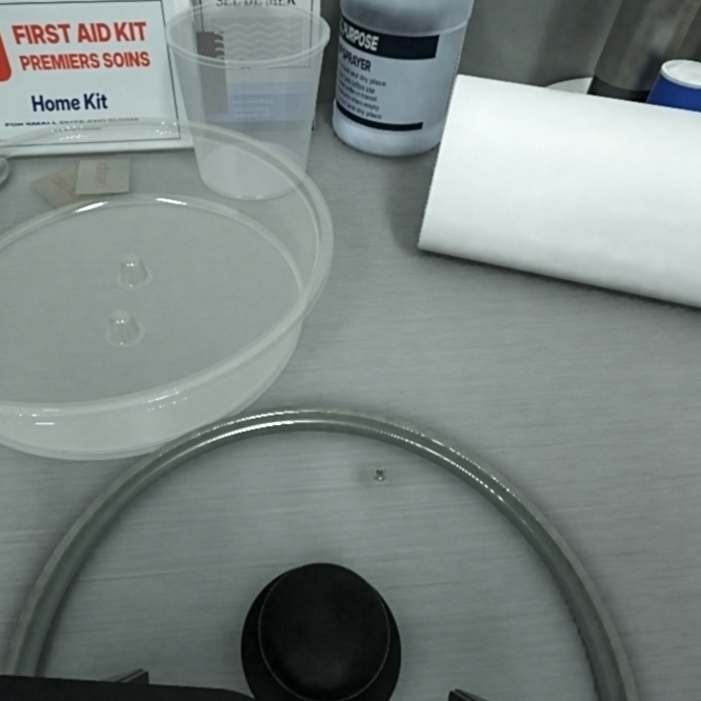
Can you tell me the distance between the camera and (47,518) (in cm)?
26.7

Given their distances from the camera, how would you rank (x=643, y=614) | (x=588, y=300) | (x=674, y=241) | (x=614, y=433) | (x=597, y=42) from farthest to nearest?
(x=597, y=42) > (x=588, y=300) > (x=674, y=241) > (x=614, y=433) > (x=643, y=614)

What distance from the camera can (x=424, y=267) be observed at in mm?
415

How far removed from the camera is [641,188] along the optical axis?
35.3 cm

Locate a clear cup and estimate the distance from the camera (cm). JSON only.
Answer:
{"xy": [248, 59], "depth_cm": 46.1}

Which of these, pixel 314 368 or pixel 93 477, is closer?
pixel 93 477

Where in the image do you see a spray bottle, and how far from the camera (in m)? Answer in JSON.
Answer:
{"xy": [411, 72], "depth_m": 0.454}

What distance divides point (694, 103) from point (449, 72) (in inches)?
6.80

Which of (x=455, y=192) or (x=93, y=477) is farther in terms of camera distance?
(x=455, y=192)

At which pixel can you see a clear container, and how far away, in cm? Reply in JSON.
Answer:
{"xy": [31, 259], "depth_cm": 38.2}

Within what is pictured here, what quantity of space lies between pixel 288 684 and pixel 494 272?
1.006 feet

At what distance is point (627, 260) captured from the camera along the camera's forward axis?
14.61 inches

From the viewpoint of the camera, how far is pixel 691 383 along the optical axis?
0.364m

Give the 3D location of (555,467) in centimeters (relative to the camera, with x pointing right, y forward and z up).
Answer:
(10.5, 31.6, -6.1)

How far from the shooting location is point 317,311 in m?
0.377

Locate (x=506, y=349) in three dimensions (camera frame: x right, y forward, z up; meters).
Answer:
(0.094, 0.369, 0.000)

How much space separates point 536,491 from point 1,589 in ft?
0.845

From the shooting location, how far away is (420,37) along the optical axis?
17.15 inches

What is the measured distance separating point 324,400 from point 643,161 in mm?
228

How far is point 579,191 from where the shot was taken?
1.170 ft
